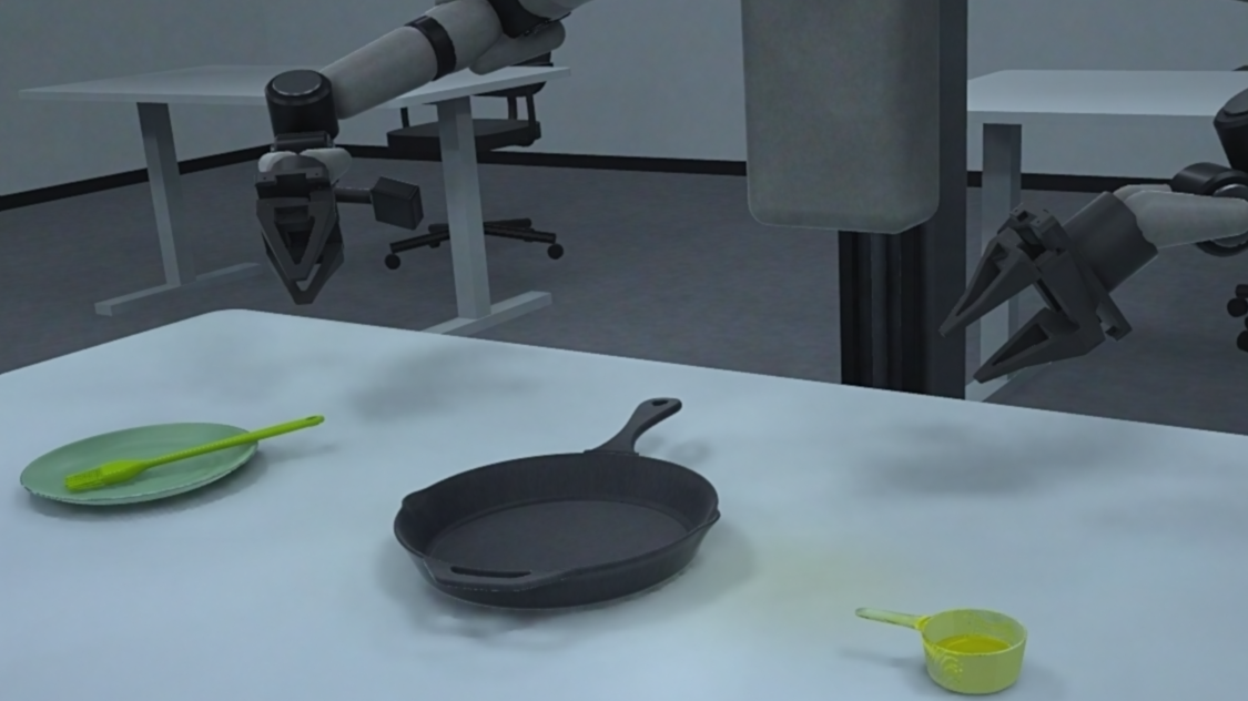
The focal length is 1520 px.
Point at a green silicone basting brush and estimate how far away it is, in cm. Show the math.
Pixel: (123, 469)
Edges: (65, 485), (323, 420)
Apparent span = √((323 − 65)² + (485 − 420)²) = 266 px
Actual span ≈ 20.5 cm
Depth = focal length × actual span / apparent span = 1520 × 20.5 / 266 = 117.1 cm
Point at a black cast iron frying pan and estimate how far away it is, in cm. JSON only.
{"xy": [455, 529], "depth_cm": 107.3}
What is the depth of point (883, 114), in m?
1.328
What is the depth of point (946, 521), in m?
1.055
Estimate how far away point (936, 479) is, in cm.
113.4
